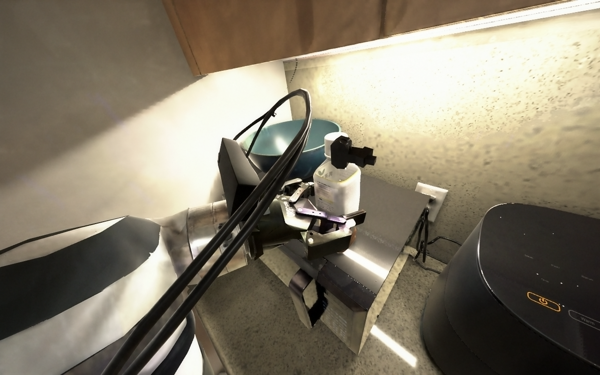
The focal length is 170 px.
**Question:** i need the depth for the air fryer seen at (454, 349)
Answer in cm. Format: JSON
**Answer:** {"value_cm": 32.0}

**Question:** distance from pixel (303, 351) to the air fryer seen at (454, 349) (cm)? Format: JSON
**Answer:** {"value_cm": 31.8}

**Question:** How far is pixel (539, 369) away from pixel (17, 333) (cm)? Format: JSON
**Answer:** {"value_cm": 46.9}

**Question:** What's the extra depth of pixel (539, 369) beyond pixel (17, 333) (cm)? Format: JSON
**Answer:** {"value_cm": 15.1}

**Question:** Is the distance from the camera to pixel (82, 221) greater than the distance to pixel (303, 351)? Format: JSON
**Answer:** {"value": false}

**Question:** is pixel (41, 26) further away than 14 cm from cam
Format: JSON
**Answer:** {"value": true}

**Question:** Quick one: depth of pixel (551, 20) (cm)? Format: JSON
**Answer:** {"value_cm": 24.6}

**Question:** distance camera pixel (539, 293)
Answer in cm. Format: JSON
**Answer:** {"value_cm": 22.8}

